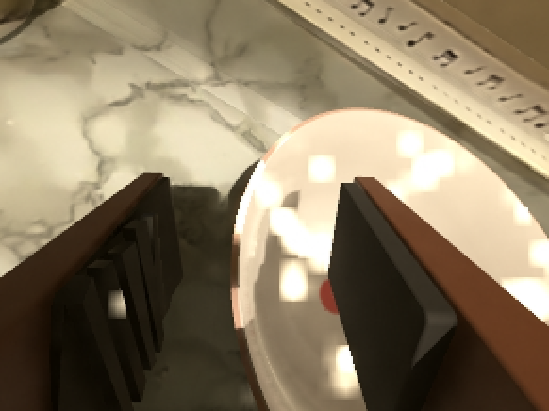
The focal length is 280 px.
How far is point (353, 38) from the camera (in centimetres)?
12.6

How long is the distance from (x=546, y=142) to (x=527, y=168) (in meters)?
0.023

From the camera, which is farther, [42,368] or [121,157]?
[121,157]

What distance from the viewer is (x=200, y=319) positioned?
107mm

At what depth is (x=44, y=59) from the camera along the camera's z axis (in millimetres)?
120

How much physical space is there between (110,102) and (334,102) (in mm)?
110

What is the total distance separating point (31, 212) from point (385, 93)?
15.5 cm

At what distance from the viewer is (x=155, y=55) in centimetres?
14.3

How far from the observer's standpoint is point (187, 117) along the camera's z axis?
137mm

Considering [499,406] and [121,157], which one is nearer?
[499,406]

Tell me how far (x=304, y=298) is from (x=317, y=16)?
0.399 feet

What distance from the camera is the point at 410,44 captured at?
0.135 m

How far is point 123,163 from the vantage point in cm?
11.7

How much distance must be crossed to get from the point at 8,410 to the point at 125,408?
1.8cm

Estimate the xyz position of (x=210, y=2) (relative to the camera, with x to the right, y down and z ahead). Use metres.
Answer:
(-0.031, -0.095, 0.124)

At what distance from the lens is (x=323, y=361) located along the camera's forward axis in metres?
0.108

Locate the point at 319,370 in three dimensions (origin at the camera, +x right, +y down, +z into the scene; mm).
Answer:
(15, 57, 105)

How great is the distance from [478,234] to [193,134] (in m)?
0.128

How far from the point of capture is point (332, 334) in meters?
0.115

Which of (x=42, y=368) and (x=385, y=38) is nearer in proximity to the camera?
(x=42, y=368)

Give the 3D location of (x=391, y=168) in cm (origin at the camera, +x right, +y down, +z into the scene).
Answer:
(4.5, -1.5, 11.5)
